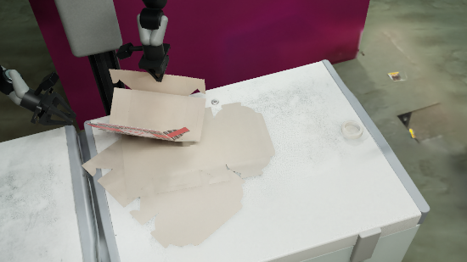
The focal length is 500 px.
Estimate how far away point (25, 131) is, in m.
2.754
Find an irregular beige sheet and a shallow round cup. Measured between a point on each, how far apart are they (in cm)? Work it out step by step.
Irregular beige sheet: pixel (242, 134), depth ≈ 148.9 cm
Shallow round cup: pixel (347, 126), depth ≈ 147.8 cm
Offset in the image plane ≈ 31.3 cm
Depth offset = 148.9 − 147.8 = 1.1 cm
Total distance = √(offset in the image plane² + depth offset²) = √(31.3² + 1.1²) = 31.3 cm
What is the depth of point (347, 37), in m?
2.774
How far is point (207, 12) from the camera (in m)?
2.386
